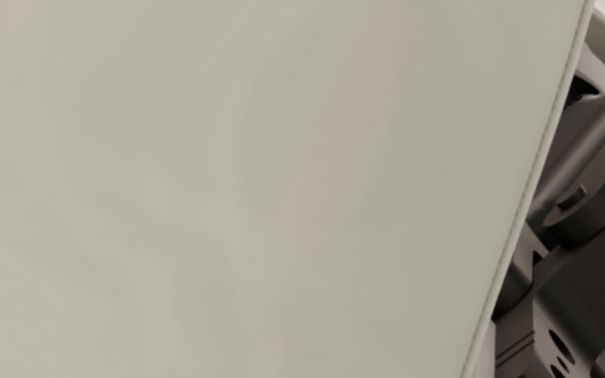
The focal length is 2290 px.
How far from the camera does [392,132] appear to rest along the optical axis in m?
0.178

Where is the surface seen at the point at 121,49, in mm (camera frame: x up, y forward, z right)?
(9, 153, -12)

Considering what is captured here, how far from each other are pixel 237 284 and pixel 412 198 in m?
0.023

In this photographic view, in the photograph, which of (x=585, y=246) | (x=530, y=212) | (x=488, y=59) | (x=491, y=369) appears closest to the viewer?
(x=488, y=59)

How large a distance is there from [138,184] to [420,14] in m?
0.030

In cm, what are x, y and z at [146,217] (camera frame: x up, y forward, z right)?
(-0.2, 15.9, -1.1)

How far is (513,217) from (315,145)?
42 mm

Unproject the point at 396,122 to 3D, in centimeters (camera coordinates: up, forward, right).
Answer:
(0.5, 17.8, 0.7)

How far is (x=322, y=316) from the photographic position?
0.588ft

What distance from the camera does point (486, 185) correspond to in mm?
197

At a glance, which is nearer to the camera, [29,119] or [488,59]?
[29,119]

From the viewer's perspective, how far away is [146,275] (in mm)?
160

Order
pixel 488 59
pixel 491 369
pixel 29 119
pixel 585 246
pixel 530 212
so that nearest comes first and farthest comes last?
1. pixel 29 119
2. pixel 488 59
3. pixel 491 369
4. pixel 585 246
5. pixel 530 212

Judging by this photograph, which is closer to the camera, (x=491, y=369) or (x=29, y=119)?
(x=29, y=119)

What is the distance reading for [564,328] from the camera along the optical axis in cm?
34.1

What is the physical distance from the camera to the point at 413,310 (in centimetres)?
19.4

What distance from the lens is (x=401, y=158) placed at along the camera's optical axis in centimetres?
18.1

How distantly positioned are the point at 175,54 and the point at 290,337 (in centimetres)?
2.9

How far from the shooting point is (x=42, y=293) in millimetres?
152

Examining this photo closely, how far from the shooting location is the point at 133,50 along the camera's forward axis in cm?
15.4

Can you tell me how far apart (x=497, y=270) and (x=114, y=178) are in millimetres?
62
